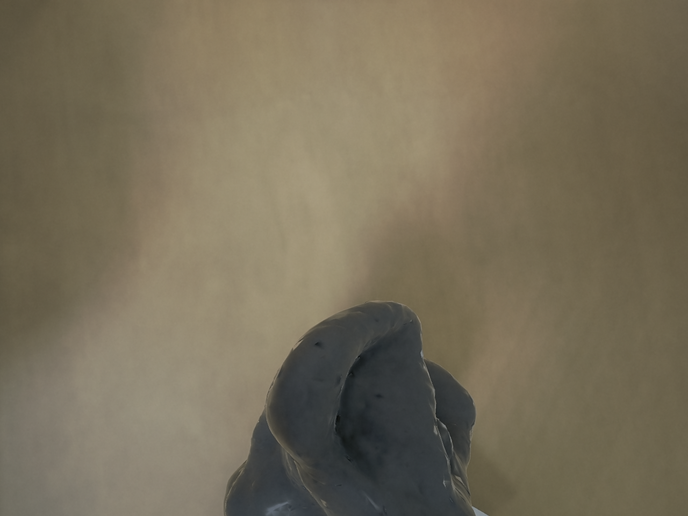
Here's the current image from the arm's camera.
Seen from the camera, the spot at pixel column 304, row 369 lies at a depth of 10.7 centimeters.
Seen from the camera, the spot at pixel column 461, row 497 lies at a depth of 13.3 centimeters.
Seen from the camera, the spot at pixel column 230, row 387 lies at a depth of 26.2 centimeters.
